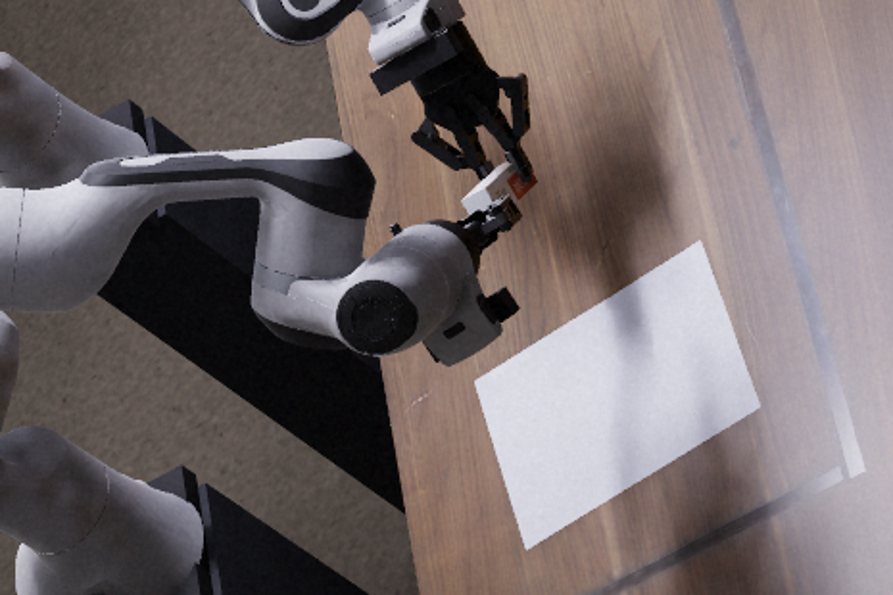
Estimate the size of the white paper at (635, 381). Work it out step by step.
Physical size ~ 27.9 cm
Edge pixels: (499, 464), (731, 323)
Size in the image = sqrt((731 - 499)**2 + (464 - 323)**2) = 271 px
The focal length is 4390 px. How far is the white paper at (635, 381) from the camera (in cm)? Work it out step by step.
Depth = focal length * physical size / size in the image = 4390 * 27.9 / 271 = 452.0 cm
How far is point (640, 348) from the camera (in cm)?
434.3
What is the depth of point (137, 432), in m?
5.896
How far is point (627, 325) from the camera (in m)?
4.367
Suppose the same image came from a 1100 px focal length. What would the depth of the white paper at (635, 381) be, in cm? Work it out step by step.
Depth = focal length * physical size / size in the image = 1100 * 27.9 / 271 = 113.2 cm
